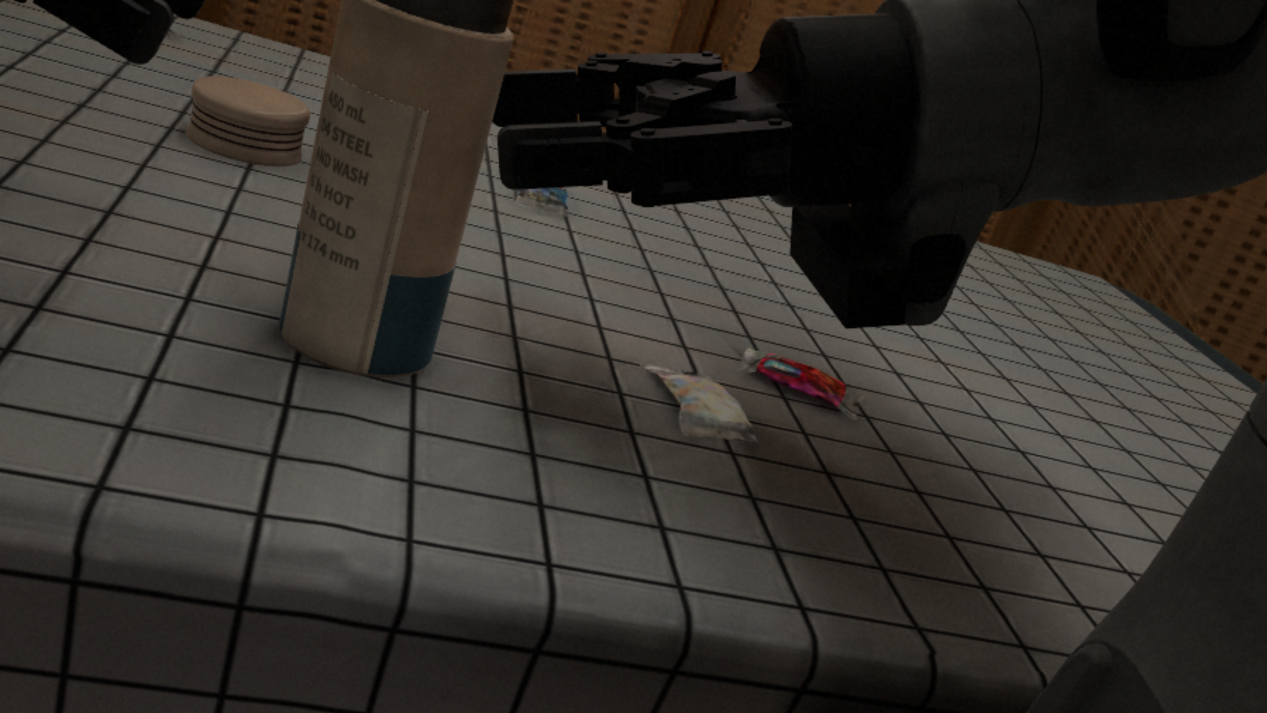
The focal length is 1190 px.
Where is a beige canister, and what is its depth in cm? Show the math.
Location: (395, 169)
Edge pixels: (310, 163), (473, 195)
Size in the image = sqrt((473 - 310)^2 + (195 - 163)^2) = 166 px
Real size: about 6.3 cm
Distance = focal length * real size / size in the image = 1190 * 6.3 / 166 = 45.2 cm
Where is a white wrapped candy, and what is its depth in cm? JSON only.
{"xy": [696, 396], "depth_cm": 55.2}
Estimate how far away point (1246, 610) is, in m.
0.261
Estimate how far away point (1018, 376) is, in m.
0.772
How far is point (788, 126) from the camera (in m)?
0.423
